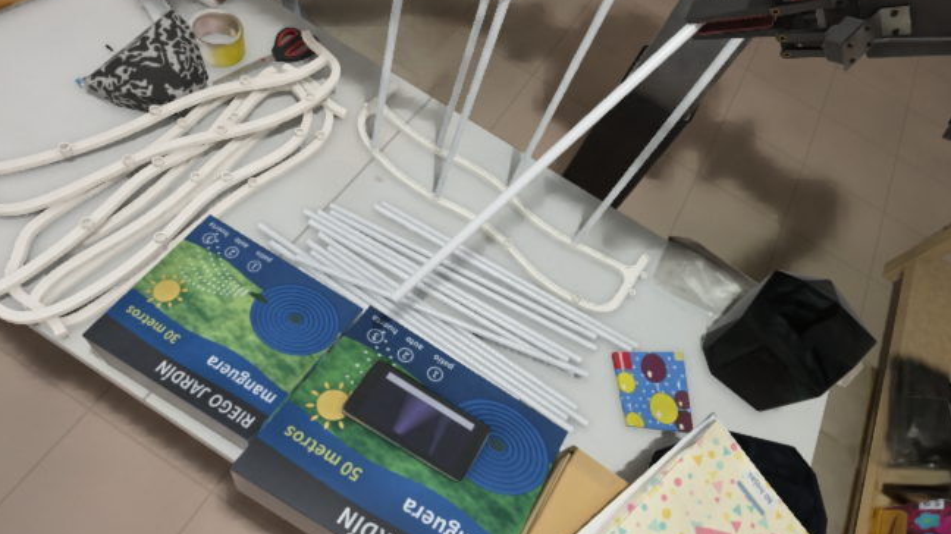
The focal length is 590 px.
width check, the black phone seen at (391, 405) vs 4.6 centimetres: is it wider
yes
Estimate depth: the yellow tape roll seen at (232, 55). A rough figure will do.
104 centimetres, roughly.
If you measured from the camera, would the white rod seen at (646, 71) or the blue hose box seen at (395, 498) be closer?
The white rod sits closer.
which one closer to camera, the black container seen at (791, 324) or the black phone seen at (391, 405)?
the black phone
